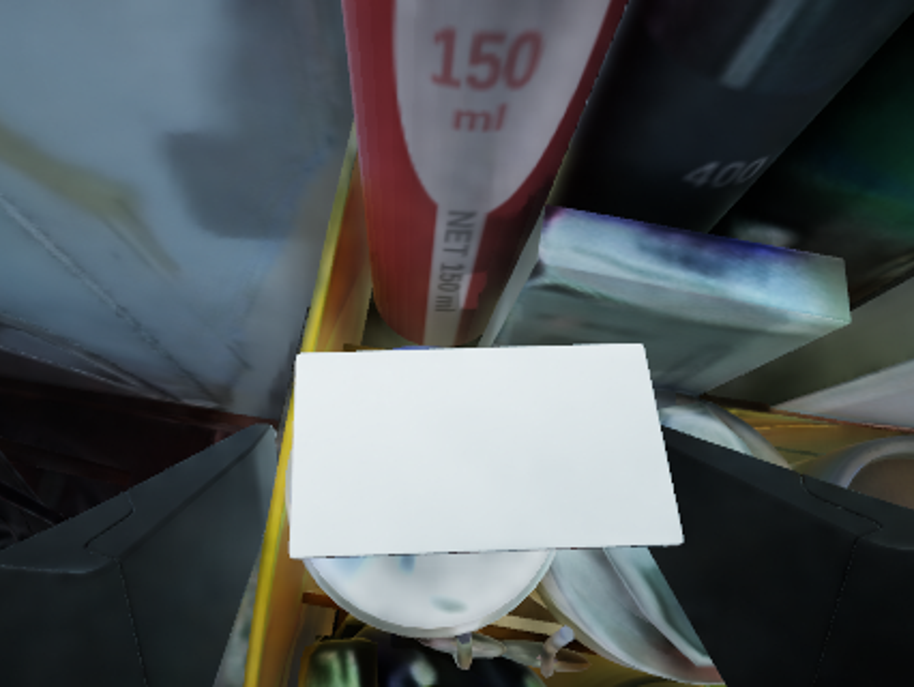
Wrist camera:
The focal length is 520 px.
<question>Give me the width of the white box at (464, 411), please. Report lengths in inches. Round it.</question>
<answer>The white box at (464, 411) is approximately 1 in in width.</answer>
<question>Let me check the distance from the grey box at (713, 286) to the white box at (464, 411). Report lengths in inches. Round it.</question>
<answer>The grey box at (713, 286) and the white box at (464, 411) are 4 in apart.</answer>
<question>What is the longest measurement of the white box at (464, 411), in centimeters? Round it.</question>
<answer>Measured along its longest side, the white box at (464, 411) is about 4 cm.</answer>
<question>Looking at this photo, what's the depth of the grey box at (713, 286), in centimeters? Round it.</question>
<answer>In camera coordinates, the grey box at (713, 286) has a depth of 13 cm.</answer>
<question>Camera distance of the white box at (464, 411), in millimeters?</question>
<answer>Looking through the camera, the white box at (464, 411) is about 63 mm away.</answer>
